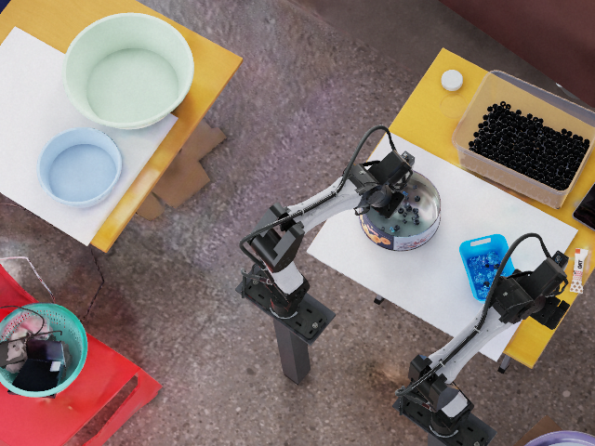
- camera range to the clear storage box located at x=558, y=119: 4.5 m.
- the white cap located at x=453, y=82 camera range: 4.6 m.
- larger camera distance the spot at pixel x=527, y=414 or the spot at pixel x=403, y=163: The spot at pixel x=527, y=414.
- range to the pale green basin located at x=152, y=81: 4.7 m.
